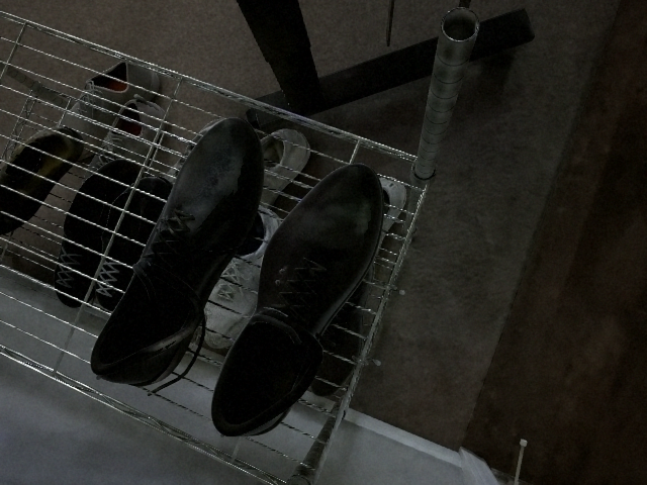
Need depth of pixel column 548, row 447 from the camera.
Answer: 1.076 m
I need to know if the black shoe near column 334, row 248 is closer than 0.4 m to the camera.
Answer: no
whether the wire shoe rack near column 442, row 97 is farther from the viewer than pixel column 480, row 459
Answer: no
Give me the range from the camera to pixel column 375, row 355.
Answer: 1.137 m
